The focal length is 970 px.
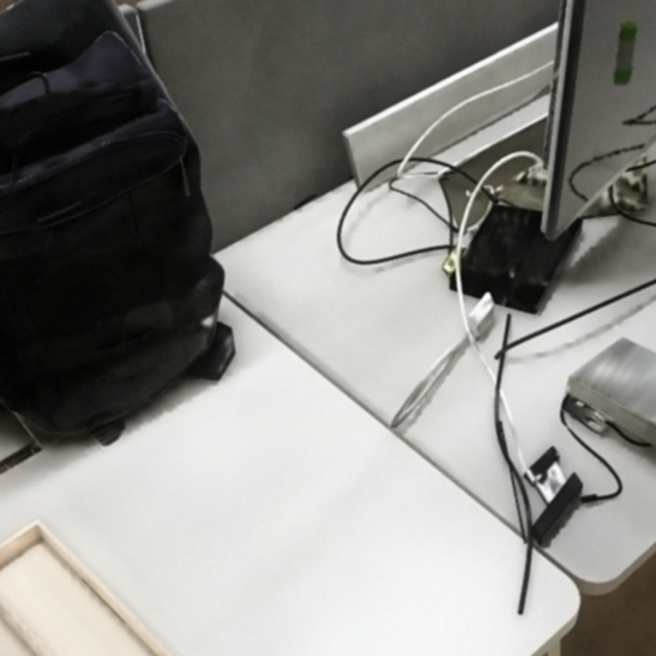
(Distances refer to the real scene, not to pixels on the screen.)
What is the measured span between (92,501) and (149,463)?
0.082 metres

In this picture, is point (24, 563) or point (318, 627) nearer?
point (318, 627)

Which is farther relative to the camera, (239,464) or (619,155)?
(619,155)

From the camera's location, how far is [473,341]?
129.4 cm

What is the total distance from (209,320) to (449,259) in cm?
37.2

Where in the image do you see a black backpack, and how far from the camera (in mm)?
[70, 248], 1158 mm

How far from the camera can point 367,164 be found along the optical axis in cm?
157.3

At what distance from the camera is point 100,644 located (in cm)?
100.9

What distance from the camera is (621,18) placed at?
119.3 cm

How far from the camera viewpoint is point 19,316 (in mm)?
1173

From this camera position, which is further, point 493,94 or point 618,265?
point 493,94

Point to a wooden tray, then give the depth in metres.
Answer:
(44, 614), 1.039 metres

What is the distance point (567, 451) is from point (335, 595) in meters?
0.335

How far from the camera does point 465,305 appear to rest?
53.68 inches

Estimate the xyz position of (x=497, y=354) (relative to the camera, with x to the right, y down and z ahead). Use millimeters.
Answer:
(222, 35, 1274)

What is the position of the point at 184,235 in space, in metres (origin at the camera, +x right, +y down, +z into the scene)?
(-0.183, -0.117, 1.232)

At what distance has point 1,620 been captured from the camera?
1.036 m

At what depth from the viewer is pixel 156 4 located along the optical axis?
3.990ft

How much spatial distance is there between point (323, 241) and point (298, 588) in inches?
23.91
